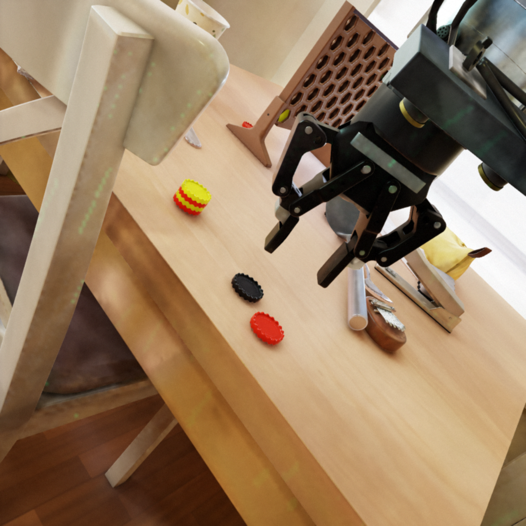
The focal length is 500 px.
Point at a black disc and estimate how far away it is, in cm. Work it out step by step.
Location: (239, 284)
Opposite edges: (234, 275), (259, 300)
Apparent size = sqrt((259 - 234)**2 + (300 - 275)**2) = 35 px
Real size ~ 3.2 cm
Distance from the camera = focal length * real size / apparent size = 500 * 3.2 / 35 = 45.7 cm
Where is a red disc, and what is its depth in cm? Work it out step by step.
Location: (259, 325)
Opposite edges: (252, 315), (281, 341)
Apparent size = sqrt((281 - 252)**2 + (341 - 315)**2) = 39 px
Real size ~ 3.2 cm
Distance from the camera = focal length * real size / apparent size = 500 * 3.2 / 39 = 41.0 cm
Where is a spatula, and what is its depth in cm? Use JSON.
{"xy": [359, 305], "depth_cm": 53.6}
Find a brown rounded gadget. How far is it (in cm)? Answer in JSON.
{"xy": [378, 324], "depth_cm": 54.2}
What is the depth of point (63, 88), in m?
0.343
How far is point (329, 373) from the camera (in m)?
0.444
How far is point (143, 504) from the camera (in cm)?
107.1
